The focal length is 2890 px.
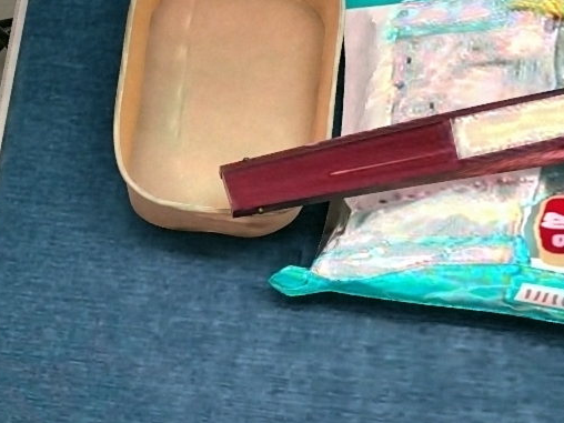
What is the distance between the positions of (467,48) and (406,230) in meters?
0.117

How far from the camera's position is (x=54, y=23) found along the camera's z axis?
1.642 meters

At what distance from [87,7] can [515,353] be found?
0.315m

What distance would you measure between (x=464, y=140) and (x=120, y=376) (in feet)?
0.740

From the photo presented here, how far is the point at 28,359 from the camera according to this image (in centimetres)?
156.4

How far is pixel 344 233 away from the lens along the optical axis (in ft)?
5.162

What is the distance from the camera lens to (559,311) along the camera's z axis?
1564mm

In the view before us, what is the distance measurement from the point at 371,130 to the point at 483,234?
85 millimetres

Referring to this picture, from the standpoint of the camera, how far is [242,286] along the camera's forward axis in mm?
1585

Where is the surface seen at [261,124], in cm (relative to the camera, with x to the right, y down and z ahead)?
(-1.2, -4.9, 161.9)

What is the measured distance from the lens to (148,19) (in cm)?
163.3

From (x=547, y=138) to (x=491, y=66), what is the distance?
6.8cm

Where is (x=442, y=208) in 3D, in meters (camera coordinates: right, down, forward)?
(0.088, -0.002, 1.576)

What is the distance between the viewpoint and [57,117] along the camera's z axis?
162.0cm

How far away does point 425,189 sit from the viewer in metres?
1.581

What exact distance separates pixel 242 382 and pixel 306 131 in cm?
15.2

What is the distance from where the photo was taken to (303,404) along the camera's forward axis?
1561mm

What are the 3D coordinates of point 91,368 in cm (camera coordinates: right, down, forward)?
(-10.3, 8.5, 156.4)
